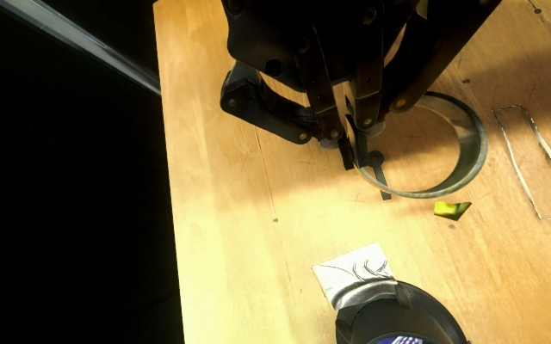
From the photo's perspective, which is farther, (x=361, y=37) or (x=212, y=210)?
(x=212, y=210)

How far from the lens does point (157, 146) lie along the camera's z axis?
658 mm

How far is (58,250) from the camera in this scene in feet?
1.233

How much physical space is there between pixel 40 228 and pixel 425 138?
583 millimetres

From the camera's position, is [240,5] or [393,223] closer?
[240,5]

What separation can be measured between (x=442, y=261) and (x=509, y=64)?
19.6 centimetres

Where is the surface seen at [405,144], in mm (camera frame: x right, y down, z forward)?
(134, -29, 217)

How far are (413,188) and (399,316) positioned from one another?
4.44 inches

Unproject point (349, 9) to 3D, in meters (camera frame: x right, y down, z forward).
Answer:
(0.029, -0.064, 0.083)

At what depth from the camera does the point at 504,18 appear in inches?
8.24

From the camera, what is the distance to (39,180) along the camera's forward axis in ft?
1.200

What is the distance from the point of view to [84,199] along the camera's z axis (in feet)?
1.393

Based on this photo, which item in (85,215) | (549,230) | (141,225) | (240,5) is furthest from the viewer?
(141,225)

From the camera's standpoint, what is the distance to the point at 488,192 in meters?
0.188

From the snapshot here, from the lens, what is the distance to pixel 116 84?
54.8 cm

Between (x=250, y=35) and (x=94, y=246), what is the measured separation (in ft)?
1.758

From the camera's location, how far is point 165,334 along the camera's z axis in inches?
18.70

